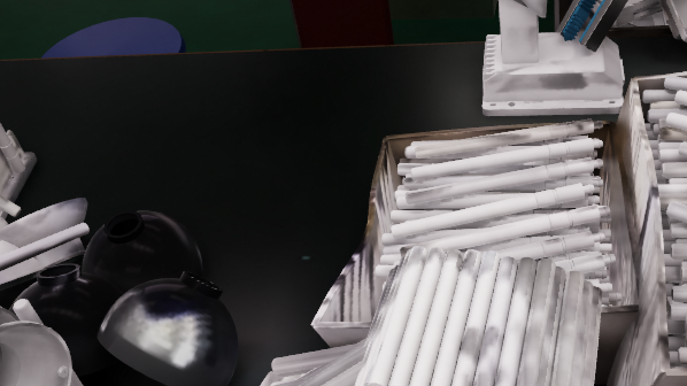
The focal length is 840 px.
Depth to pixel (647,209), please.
roughly 55.6 cm
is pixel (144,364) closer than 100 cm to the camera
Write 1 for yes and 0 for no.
1
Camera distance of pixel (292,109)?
roughly 87.3 cm
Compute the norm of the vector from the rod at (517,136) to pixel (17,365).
roughly 40.5 cm
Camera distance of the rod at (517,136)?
roughly 67.2 cm
